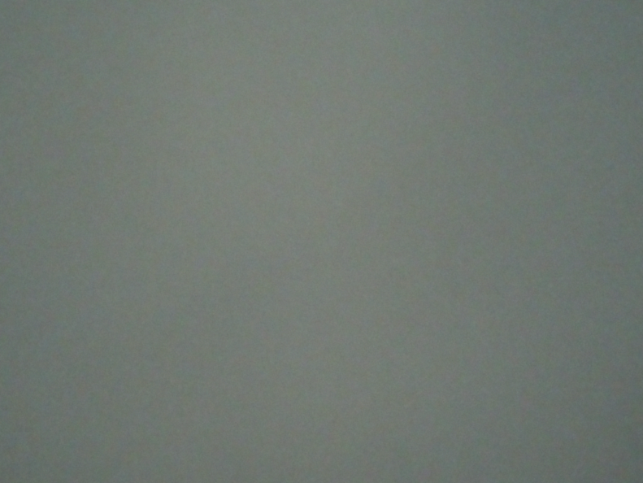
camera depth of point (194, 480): 68.3 cm
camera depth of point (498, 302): 62.6 cm
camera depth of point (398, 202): 62.0 cm
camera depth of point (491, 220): 61.5 cm
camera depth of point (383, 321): 63.9 cm
